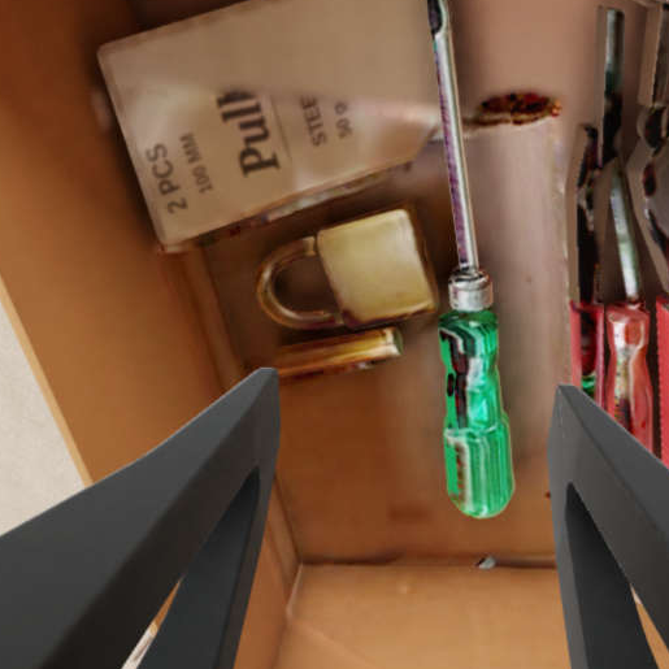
Let me know the depth of the brass padlock at (379,251). Answer in millimetres. Tell me briefly.

Approximately 216 mm.

the depth at point (411,521)? Answer in millimetres. Tell me briefly.

It's 300 mm away.

From where this photo was taken, how far away is the brass cylinder at (377,343)? Answer in millimetres. Tell me briefly.

It's about 240 mm away.

Which of point (208,543) and point (596,238) is the camera farther from? Tell me briefly.

Point (596,238) is the farther one.

